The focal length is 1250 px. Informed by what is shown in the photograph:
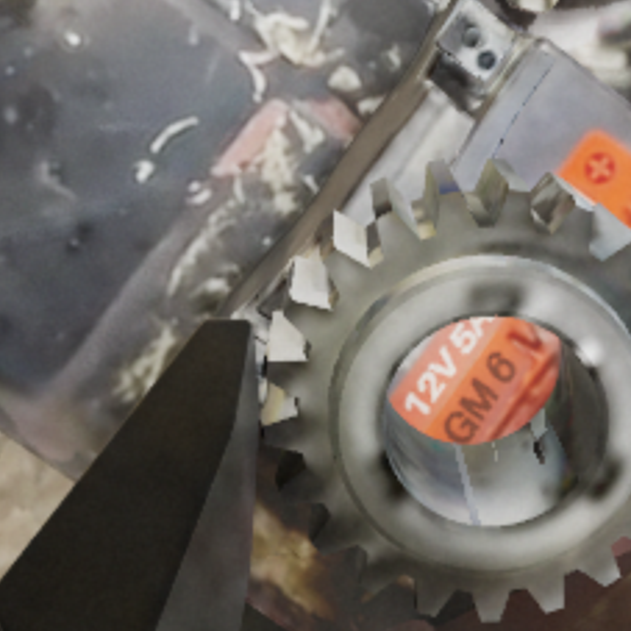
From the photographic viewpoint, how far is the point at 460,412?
275 mm

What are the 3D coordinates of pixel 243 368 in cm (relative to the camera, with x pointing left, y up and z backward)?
(0.6, -0.4, -9.7)

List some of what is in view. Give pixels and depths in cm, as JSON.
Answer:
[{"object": "small thick gear", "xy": [479, 237], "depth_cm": 10.1}]

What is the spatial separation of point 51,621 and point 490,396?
0.676 feet

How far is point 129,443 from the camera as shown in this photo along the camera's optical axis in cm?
8.9

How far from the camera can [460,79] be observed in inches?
10.69

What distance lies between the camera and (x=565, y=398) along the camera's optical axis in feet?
0.382

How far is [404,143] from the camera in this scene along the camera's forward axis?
10.26 inches

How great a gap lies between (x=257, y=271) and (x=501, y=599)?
0.213 metres

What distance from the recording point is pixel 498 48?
0.259 m

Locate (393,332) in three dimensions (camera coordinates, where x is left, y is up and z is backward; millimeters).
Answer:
(-6, -1, -100)

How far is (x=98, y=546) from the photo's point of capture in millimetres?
80

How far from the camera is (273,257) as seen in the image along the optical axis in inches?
12.21
